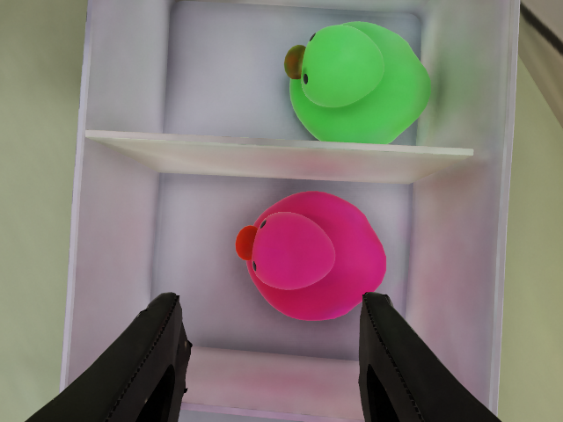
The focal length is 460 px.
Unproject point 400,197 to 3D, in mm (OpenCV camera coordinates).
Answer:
(49, -6, 190)

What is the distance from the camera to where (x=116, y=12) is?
13.8 cm

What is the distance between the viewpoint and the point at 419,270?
0.578ft

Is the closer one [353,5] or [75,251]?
[75,251]

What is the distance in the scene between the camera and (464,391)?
2.52 inches

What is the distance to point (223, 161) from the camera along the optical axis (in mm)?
154

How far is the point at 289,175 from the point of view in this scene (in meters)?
0.18

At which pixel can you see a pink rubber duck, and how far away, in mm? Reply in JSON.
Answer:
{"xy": [293, 261], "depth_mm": 139}

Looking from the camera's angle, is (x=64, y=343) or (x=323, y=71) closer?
(x=64, y=343)

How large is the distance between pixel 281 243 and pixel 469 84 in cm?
7.6

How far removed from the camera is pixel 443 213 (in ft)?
0.51

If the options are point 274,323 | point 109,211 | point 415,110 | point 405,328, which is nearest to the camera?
point 405,328

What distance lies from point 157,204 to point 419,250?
10.8 centimetres

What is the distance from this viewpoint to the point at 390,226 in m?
0.19

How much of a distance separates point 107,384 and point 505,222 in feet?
0.32

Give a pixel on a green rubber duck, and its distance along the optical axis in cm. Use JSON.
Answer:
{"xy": [346, 79], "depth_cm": 14.5}

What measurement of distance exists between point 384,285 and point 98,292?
111 millimetres

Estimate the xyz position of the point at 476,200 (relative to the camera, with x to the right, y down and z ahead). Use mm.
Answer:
(55, -3, 129)

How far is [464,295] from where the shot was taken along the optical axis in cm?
13.2
